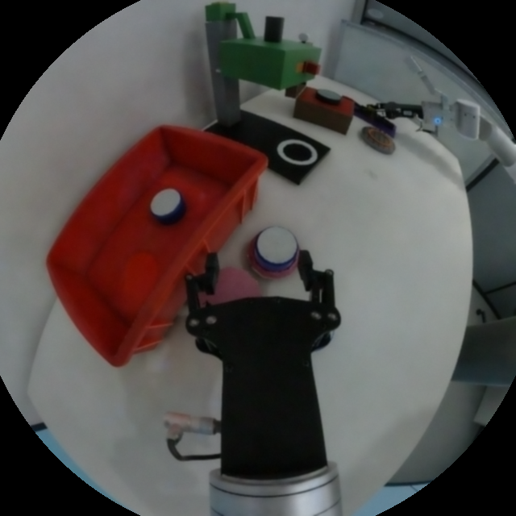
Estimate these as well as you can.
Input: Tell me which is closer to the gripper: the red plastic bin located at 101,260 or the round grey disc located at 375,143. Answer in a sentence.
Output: The red plastic bin is nearest.
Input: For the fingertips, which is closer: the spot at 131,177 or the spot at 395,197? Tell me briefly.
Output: Nearer: the spot at 131,177
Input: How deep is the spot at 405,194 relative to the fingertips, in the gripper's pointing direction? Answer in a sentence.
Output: That'd be 0.139 m.
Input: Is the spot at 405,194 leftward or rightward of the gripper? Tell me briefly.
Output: My answer: right.
